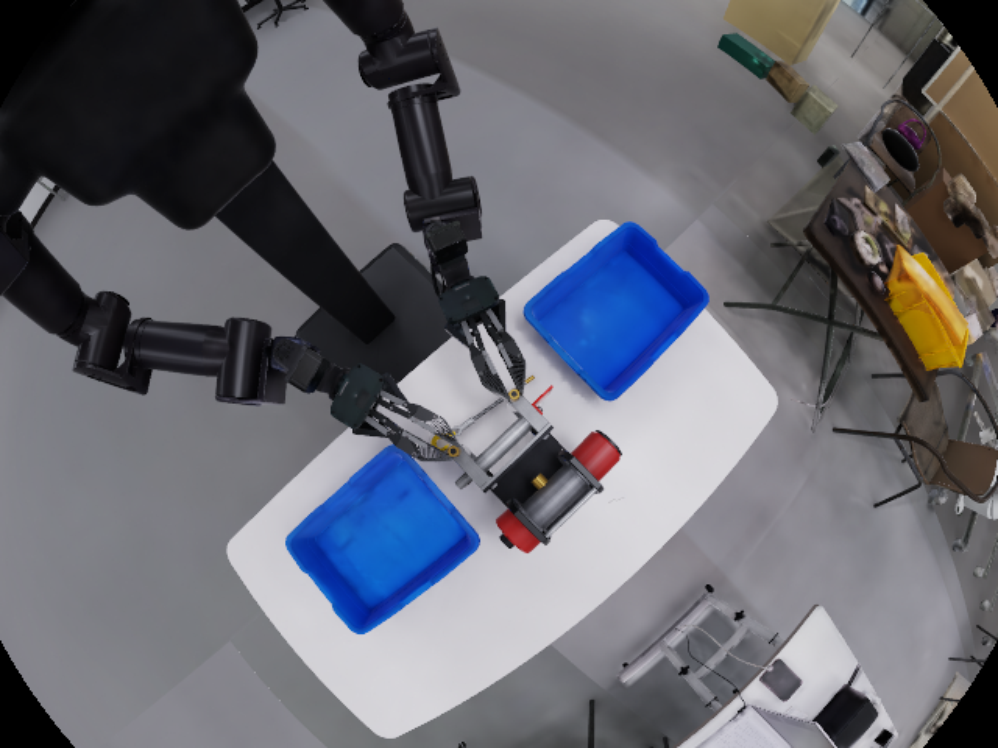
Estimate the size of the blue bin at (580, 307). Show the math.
Real span ≈ 24.0 cm
Edges: (573, 264), (663, 353)
Span in pixels = √((663 − 573)² + (353 − 264)²) = 127 px
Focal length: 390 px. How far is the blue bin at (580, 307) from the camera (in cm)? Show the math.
Distance = focal length × real span / span in pixels = 390 × 24.0 / 127 = 73.7 cm
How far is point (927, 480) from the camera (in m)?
0.92
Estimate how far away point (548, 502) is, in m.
0.53
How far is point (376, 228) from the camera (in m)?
1.70
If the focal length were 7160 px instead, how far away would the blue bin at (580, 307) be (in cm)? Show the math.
Distance = focal length × real span / span in pixels = 7160 × 24.0 / 127 = 1353.1 cm
